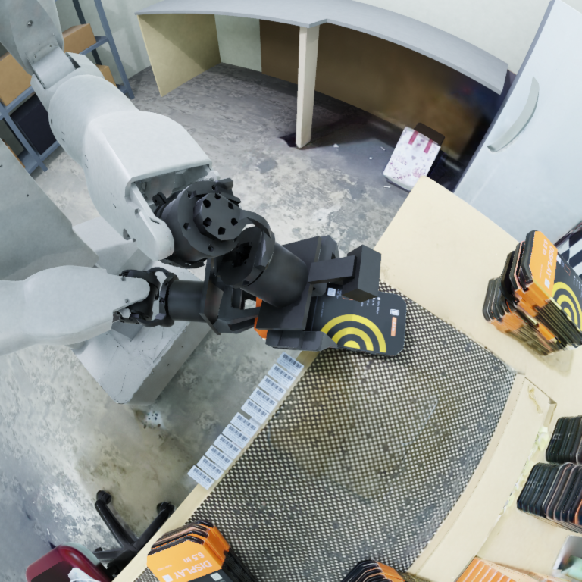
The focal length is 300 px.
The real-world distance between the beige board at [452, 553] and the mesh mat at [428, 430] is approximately 21.6cm.
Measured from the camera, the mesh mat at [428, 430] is 34.6cm away.
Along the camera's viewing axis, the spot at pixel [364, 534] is 29.2cm out.
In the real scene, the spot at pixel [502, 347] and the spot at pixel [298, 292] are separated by 35.7cm, point to point.
